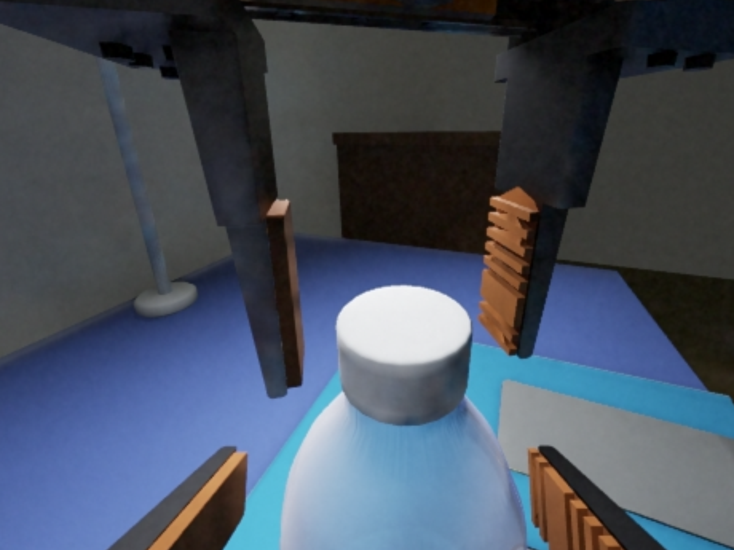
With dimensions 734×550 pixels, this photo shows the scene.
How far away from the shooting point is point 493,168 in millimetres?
675

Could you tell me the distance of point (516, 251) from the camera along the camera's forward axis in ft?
0.222

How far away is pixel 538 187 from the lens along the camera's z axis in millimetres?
61

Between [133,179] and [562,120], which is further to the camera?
[133,179]

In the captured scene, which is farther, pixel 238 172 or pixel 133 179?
pixel 133 179

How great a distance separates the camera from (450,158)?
70.5cm

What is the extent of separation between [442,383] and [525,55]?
0.070m

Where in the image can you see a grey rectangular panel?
(669,490)

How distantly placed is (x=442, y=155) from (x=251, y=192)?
74.9 centimetres

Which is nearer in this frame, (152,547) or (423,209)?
(152,547)

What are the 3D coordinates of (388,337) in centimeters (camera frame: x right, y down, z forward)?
(0.5, 1.1, 6.5)

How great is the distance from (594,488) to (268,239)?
79 millimetres

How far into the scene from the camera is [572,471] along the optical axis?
0.071 meters

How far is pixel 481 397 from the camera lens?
10.02 inches

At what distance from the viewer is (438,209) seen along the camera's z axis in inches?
30.39

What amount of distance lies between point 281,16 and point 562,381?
12.07 inches

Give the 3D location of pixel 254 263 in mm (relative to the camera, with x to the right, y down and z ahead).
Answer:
(-20, -3, 58)

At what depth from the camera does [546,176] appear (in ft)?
0.192
